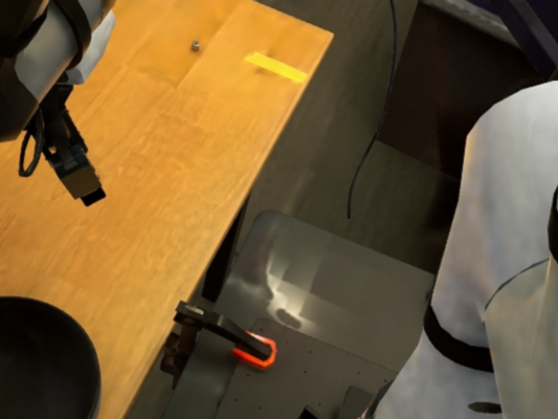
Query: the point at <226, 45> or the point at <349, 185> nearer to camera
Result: The point at <226, 45>.
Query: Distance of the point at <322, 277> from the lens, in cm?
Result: 79.3 centimeters.
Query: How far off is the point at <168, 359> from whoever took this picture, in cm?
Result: 78.2 centimeters.
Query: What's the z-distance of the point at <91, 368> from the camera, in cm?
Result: 66.3 centimeters.
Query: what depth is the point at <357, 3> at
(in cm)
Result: 238.8 centimeters.
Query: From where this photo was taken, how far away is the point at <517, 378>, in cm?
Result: 30.9 centimeters.
